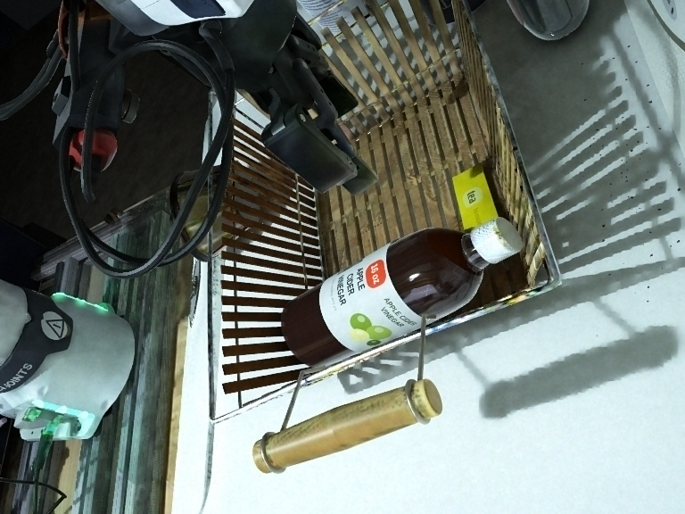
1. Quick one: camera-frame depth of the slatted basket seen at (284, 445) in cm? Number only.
35.8
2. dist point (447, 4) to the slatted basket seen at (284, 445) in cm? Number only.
43.0
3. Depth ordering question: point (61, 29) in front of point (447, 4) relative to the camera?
Yes
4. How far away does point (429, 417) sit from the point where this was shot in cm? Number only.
32.7
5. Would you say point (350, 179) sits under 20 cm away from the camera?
No
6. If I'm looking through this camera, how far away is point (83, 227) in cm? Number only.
33.8
